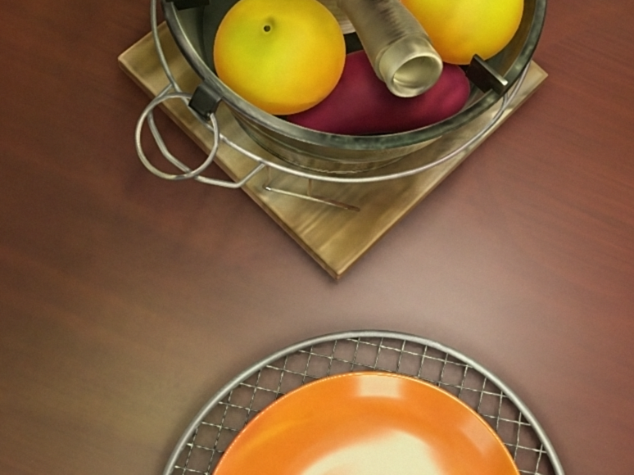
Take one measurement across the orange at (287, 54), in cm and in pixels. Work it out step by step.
Real span ≈ 7.3 cm
Opposite edges: (226, 15), (335, 85)
Span in the image = √((335 - 226)² + (85 - 15)²) = 130 px
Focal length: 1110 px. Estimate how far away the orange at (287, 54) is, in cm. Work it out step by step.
Distance = focal length × real span / span in the image = 1110 × 7.3 / 130 = 62.3 cm
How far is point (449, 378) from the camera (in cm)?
73.0
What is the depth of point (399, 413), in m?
0.701
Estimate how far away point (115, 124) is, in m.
0.758
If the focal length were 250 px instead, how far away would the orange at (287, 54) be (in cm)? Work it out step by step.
Distance = focal length × real span / span in the image = 250 × 7.3 / 130 = 14.0 cm
